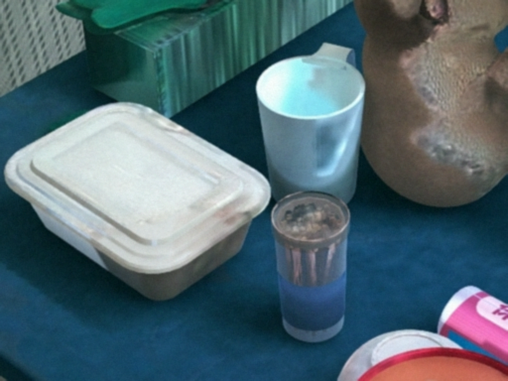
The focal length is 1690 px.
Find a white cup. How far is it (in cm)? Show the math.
Pixel: (300, 135)
Endpoints: (261, 121), (362, 124)
Size in the image = sqrt((362 - 261)^2 + (124 - 121)^2) = 101 px
True size: about 7.4 cm
Depth = focal length * true size / size in the image = 1690 * 7.4 / 101 = 123.8 cm
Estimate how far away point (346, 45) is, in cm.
145.2
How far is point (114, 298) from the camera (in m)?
1.215
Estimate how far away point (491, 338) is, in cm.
111.0
